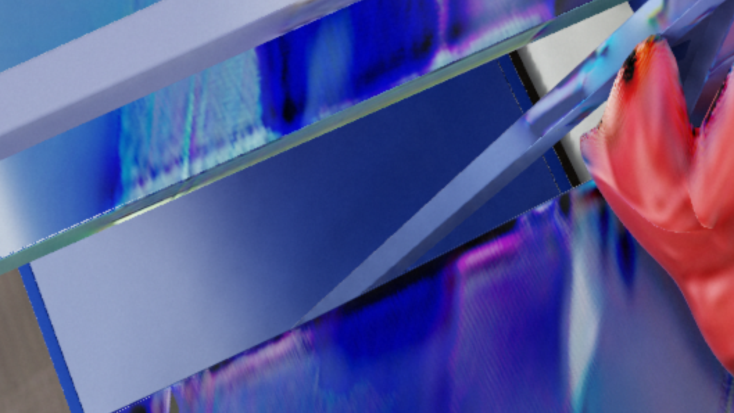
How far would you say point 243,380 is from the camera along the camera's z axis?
0.529 meters

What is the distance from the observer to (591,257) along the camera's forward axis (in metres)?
0.522

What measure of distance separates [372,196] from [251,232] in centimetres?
11.8

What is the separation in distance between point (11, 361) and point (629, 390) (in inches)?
37.38

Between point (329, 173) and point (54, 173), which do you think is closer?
point (54, 173)

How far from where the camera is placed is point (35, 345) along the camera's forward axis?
1333 millimetres

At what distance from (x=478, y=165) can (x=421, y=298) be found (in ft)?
0.293

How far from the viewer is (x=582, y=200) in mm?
527

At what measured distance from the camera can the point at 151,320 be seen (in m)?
1.220

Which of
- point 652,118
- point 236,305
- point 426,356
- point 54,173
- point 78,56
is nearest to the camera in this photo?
point 78,56

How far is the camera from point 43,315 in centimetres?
123.5

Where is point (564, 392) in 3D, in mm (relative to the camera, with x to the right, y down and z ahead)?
(77, 73, 513)

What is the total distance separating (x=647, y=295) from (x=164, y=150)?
0.210m

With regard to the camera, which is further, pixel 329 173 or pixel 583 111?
pixel 329 173

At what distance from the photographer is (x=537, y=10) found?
0.548m

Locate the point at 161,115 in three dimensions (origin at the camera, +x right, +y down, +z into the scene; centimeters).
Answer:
(-8.8, -3.9, 55.9)

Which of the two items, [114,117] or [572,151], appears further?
[572,151]

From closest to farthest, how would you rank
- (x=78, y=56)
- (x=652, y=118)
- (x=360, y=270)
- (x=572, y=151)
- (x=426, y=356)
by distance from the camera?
(x=78, y=56) → (x=652, y=118) → (x=426, y=356) → (x=360, y=270) → (x=572, y=151)

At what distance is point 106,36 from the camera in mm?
305

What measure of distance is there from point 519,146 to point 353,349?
115mm

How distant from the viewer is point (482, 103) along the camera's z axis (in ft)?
4.008

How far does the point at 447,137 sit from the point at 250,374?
0.713 metres

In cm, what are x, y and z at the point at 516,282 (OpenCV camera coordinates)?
(6.0, 3.0, 52.3)
